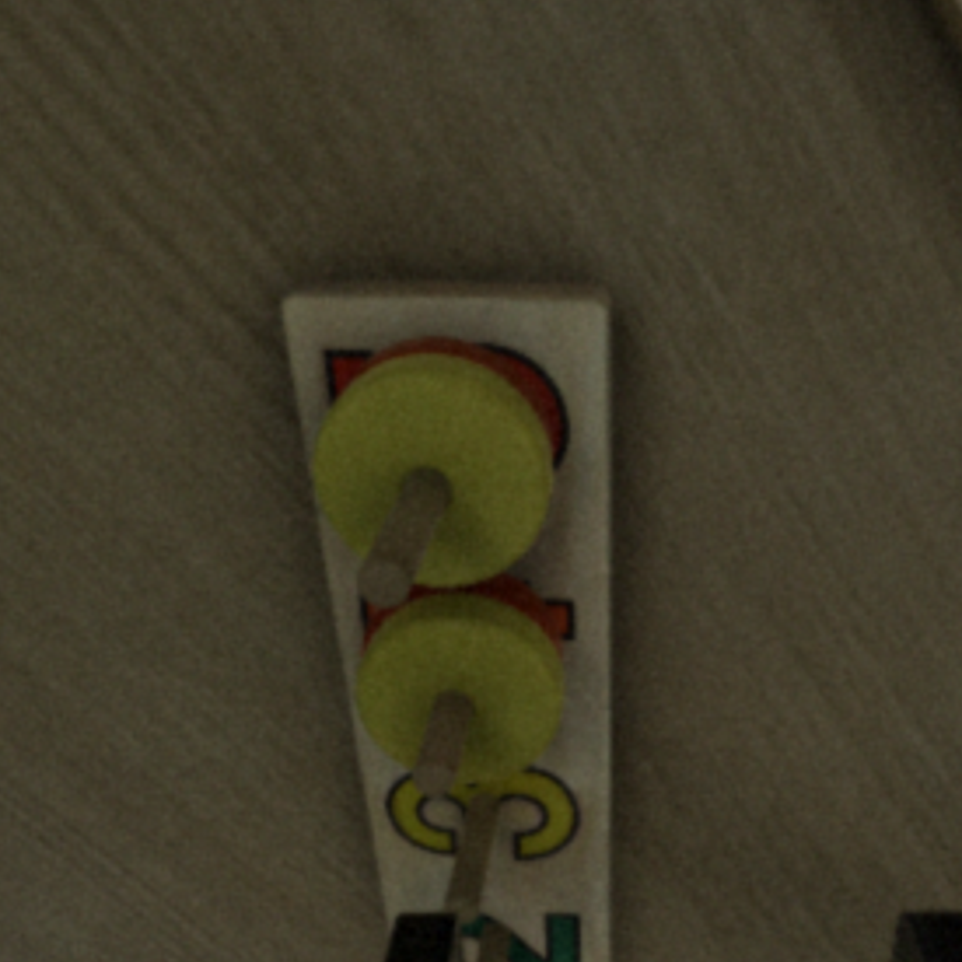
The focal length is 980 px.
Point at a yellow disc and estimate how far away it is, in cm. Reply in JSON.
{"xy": [428, 432], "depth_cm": 14.7}
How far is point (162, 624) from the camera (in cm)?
20.8
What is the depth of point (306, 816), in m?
0.235
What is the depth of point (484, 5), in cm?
14.8
